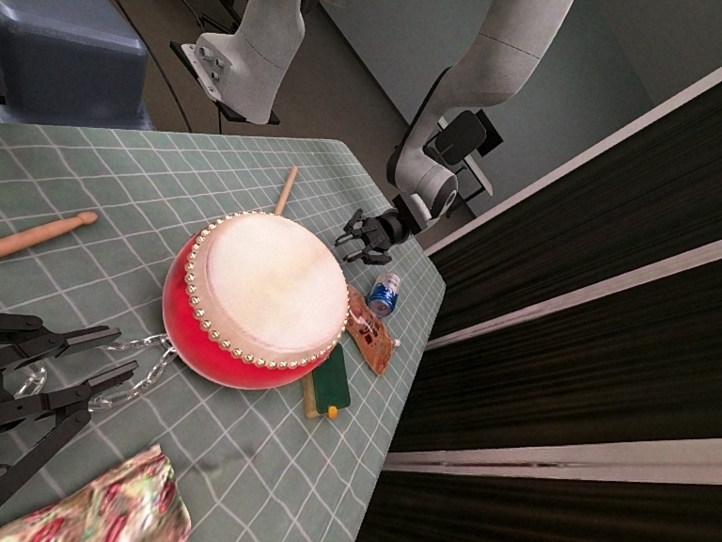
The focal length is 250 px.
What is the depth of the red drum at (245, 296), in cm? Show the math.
Actual span ≈ 20.7 cm
Endpoints: (176, 256), (332, 348)
Span in pixels = √((332 - 176)² + (348 - 256)²) = 181 px
Depth = focal length · actual span / span in pixels = 250 · 20.7 / 181 = 28.6 cm
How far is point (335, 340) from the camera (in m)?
0.333
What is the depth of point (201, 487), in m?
0.276
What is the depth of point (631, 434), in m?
0.513
